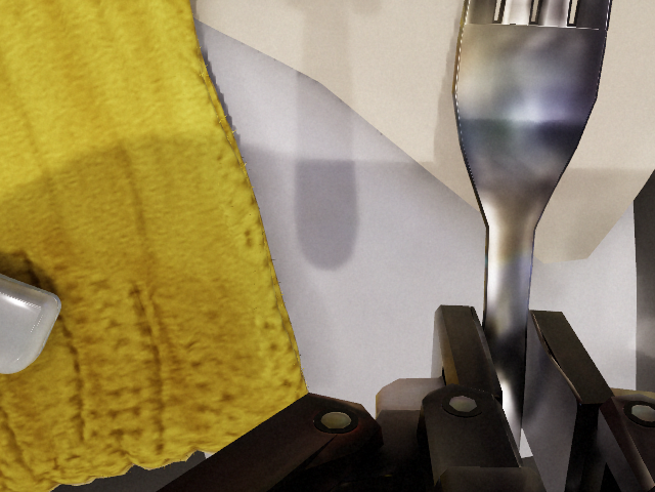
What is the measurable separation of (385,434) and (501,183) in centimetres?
5.6

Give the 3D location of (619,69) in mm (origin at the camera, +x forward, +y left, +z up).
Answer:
(254, -84, 50)

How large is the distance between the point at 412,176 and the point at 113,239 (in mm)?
91

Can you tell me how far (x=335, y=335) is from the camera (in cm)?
29.3

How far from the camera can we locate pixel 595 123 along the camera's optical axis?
0.260 meters

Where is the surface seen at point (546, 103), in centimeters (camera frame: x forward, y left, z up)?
(15.8, -3.9, 2.5)

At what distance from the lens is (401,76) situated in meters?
0.254

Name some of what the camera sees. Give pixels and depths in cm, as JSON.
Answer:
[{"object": "metal fork", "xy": [550, 78], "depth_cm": 15.7}]

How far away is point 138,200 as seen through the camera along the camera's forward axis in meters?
0.254

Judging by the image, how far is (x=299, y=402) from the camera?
123 mm

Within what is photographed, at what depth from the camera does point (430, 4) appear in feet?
0.814

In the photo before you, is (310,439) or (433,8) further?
(433,8)

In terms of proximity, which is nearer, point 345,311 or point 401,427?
point 401,427

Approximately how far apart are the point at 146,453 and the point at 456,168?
0.128 metres

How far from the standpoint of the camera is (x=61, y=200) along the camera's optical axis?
25.6 cm

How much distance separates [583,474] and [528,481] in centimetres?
4.0

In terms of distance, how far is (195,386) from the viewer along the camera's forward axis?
10.53 inches
